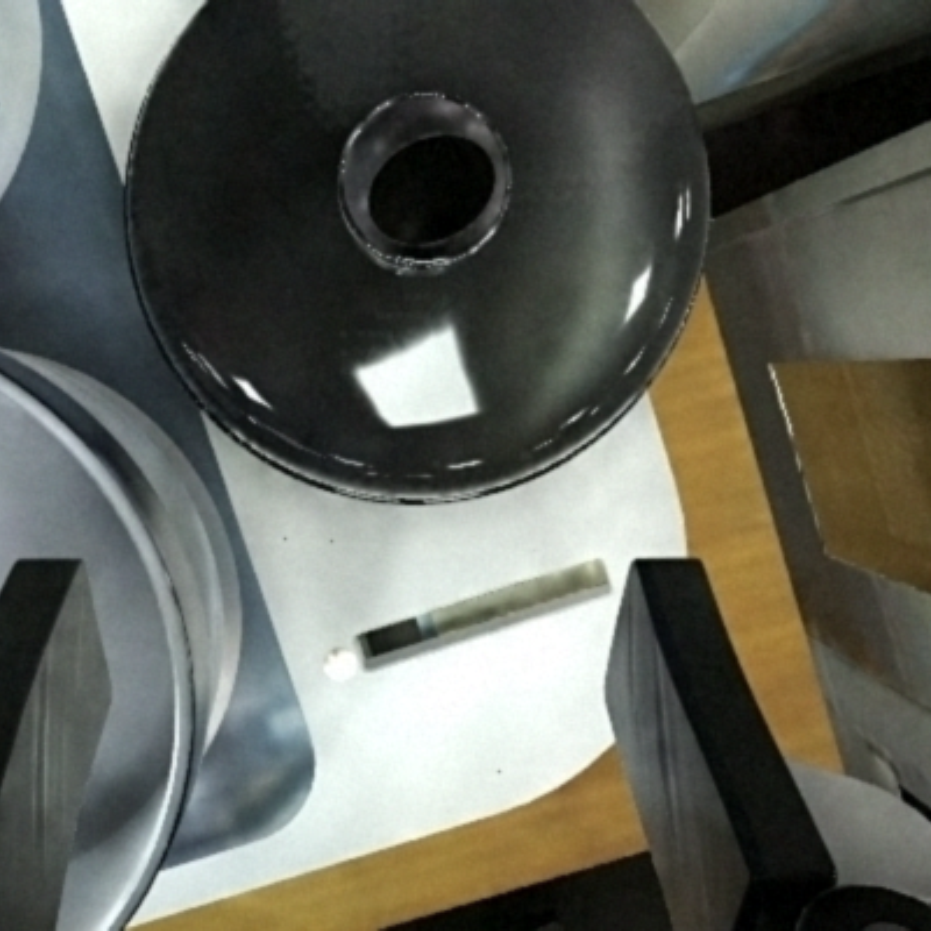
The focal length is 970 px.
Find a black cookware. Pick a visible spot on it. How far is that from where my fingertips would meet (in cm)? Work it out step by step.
Where the fingertips would meet: pixel (364, 600), depth ≈ 11.0 cm
Black cookware: pixel (452, 173), depth ≈ 16.5 cm
Ahead = object depth − fingertip depth = 16.5 − 11.0 = 5.5 cm
Right of the fingertips ≈ 1.5 cm
Down from the fingertips ≈ -6.5 cm
Distance = √(ahead² + right² + down²) = √(5.5² + 1.5² + (-6.5)²) = 8.6 cm
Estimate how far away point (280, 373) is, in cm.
18.5
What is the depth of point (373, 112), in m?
0.164
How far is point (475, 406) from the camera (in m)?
0.185
